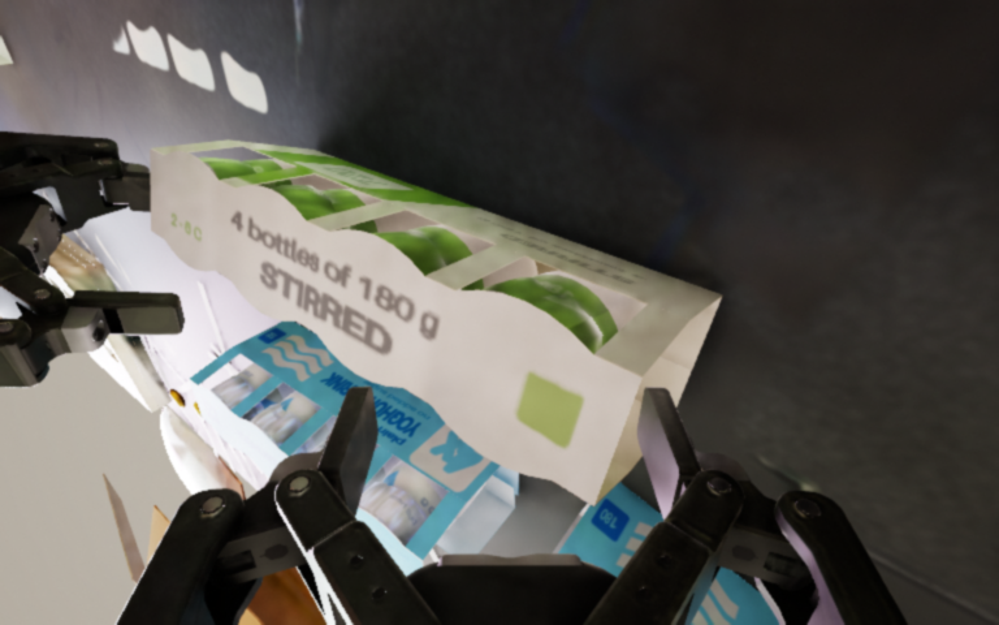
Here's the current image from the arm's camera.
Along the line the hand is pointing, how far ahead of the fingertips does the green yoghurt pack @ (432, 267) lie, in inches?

1.0

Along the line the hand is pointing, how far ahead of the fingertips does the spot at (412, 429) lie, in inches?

5.2

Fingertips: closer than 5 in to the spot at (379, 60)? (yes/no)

No

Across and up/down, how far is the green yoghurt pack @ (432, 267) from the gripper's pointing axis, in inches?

1.1 to the left, 1.3 up

